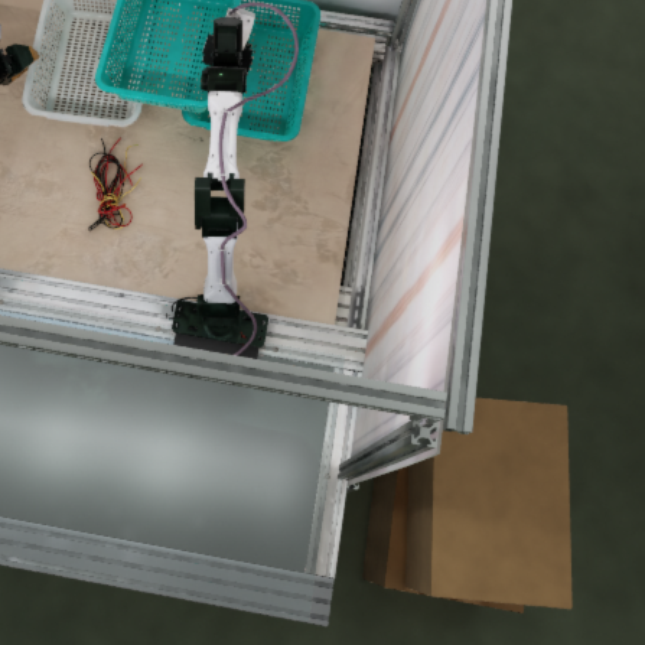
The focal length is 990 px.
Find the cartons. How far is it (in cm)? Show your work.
Location: (465, 530)
Edges: (466, 603), (483, 398)
Span in the image = sqrt((483 - 466)^2 + (603 - 398)^2) = 206 px
True span: about 40.6 cm
Depth = focal length * true span / span in the image = 990 * 40.6 / 206 = 195.1 cm
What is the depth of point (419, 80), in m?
1.97
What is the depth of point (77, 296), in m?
2.17
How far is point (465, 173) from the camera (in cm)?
128.4
